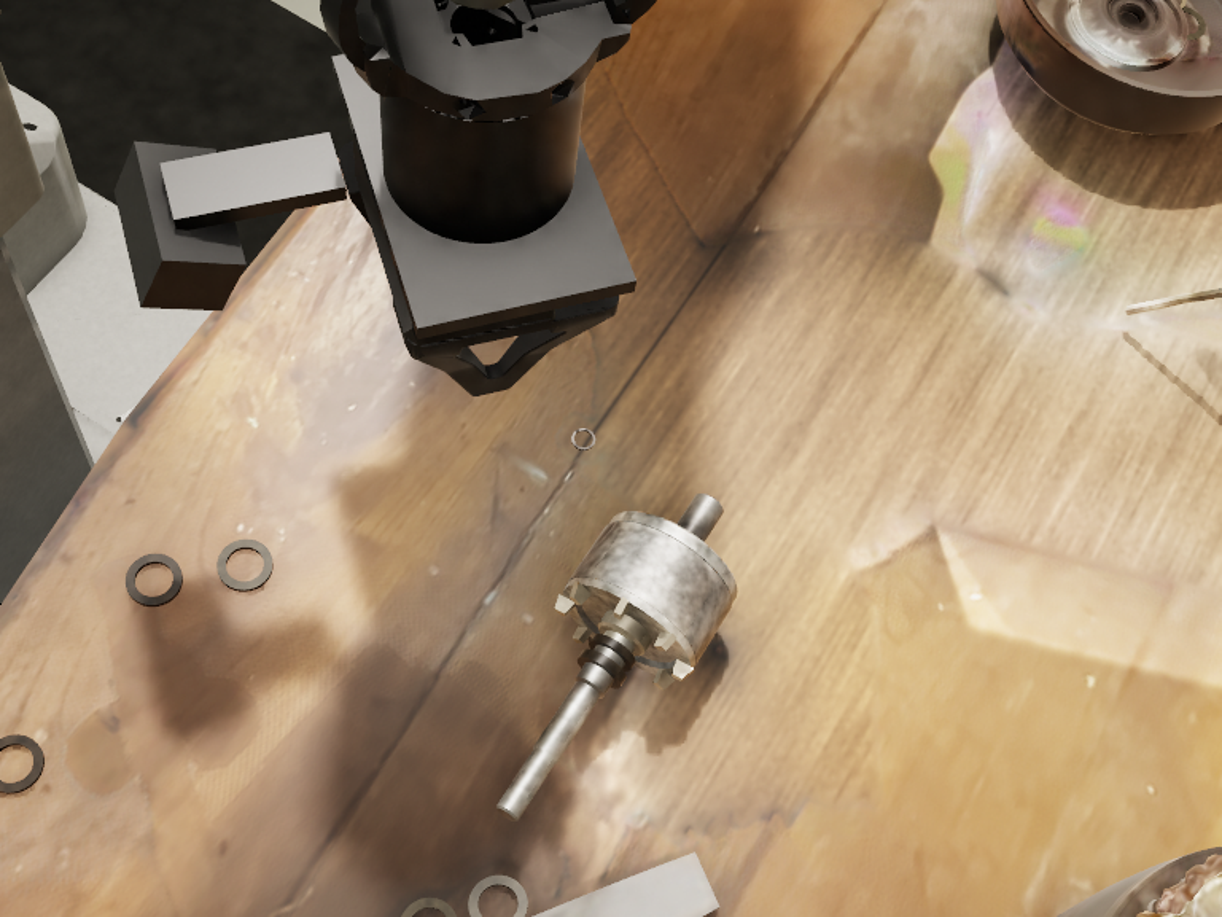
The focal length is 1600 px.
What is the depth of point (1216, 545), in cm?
62.6
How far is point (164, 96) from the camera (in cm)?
157.9
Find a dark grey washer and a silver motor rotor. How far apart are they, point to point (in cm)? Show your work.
Dark grey washer: pixel (171, 594), depth ≈ 56.8 cm
Silver motor rotor: pixel (638, 596), depth ≈ 53.3 cm
Gap in the image plane ≈ 16.6 cm
Depth gap = 56.8 - 53.3 = 3.5 cm
Total distance = √(gap in the image plane² + depth gap²) = √(16.6² + 3.5²) = 17.0 cm
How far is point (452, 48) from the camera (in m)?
0.410
